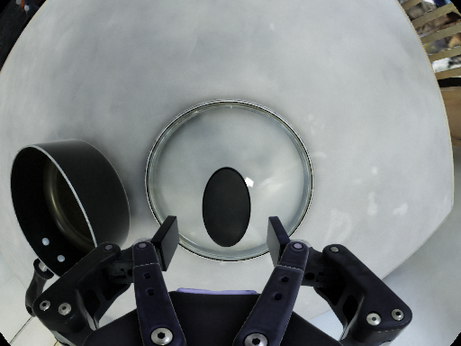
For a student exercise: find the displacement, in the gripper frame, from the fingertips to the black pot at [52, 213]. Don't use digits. left by twenty-six centimetres; down by four centimetres; forward by five centimetres
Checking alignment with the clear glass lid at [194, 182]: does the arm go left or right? left
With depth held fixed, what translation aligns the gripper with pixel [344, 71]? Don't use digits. right by thirteen centimetres; up by fourteen centimetres
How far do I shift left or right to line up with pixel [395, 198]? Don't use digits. right by twenty-three centimetres
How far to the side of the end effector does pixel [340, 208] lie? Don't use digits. right by thirteen centimetres
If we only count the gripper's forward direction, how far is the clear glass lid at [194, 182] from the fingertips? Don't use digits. three centimetres
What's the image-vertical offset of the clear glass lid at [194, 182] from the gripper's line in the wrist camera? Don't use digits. up by two centimetres
